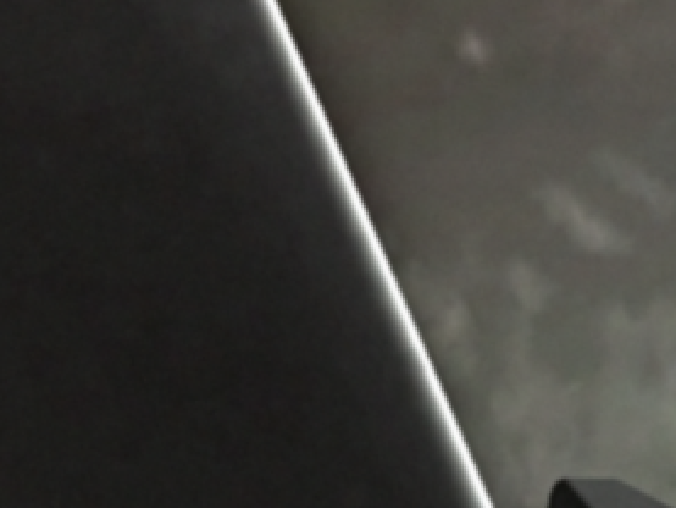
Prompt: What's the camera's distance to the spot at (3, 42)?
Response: 11.9 centimetres.

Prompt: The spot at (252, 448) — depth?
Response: 13.3 centimetres.

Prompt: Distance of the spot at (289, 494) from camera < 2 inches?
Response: No.

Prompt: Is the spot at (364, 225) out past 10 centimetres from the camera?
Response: Yes.

